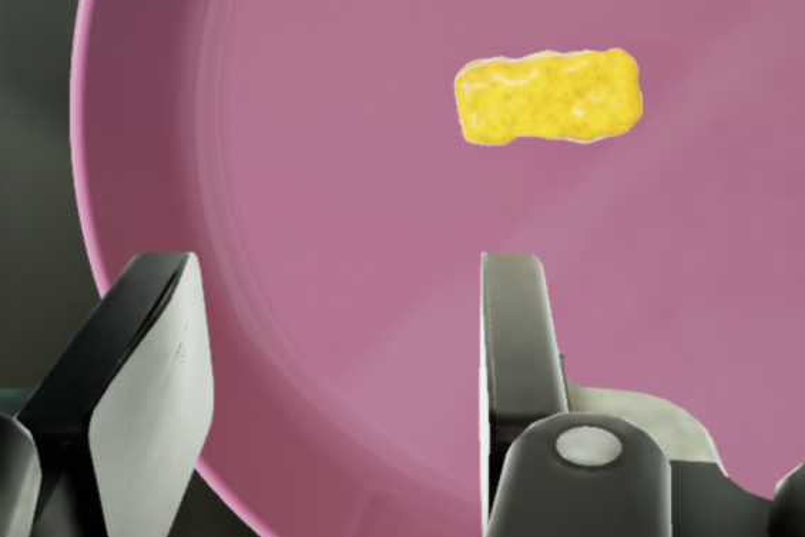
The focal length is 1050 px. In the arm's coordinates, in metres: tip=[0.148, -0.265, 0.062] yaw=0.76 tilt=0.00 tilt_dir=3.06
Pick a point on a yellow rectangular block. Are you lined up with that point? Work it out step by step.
Yellow rectangular block: at (547, 79)
Spot straight below the gripper: (374, 180)
Offset right in the image ≈ 0.026 m
Offset up in the image ≈ 0.019 m
Image right, in the arm's axes = (cos(yaw), sin(yaw)) = (cos(0.76), sin(0.76)) = (0.725, 0.689)
Image up, in the arm's axes = (-sin(yaw), cos(yaw)) = (-0.689, 0.725)
Move = offset right * image right + offset up * image up = 0.026 * (0.725, 0.689) + 0.019 * (-0.689, 0.725) = (0.006, 0.032) m
Goal = tip + move = (0.148, -0.265) + (0.006, 0.032) = (0.154, -0.233) m
Distance to move = sqrt(0.006^2 + 0.032^2) = 0.033 m
Lined up (within 0.02 m)? 0.033 >= 0.02, so no
